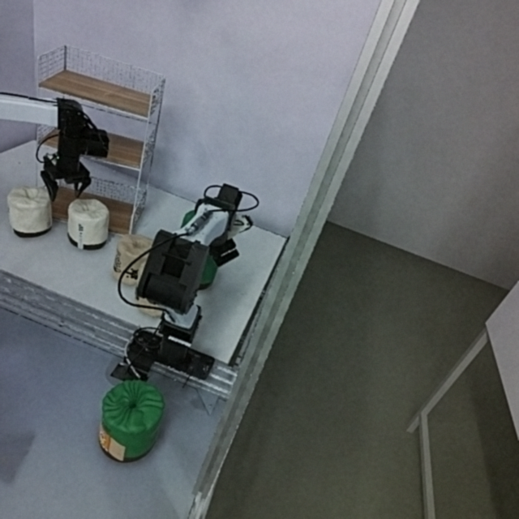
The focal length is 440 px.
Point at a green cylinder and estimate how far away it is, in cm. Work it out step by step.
Position in the image: (137, 419)
Edge pixels: (102, 414), (158, 428)
Apparent size = √((158 − 102)² + (428 − 414)²) = 58 px
True size ≈ 10.9 cm
Distance from the camera = focal length × true size / apparent size = 440 × 10.9 / 58 = 82.7 cm
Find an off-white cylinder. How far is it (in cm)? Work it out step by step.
Position in the image: (94, 232)
Edge pixels: (87, 250), (89, 199)
Apparent size = √((89 − 87)² + (250 − 199)²) = 51 px
True size ≈ 15.5 cm
Distance from the camera = focal length × true size / apparent size = 440 × 15.5 / 51 = 133.7 cm
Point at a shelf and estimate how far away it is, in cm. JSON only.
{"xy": [94, 92], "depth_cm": 123.5}
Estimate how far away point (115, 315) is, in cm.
114.9
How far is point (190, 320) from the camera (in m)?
0.958
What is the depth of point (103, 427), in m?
0.815
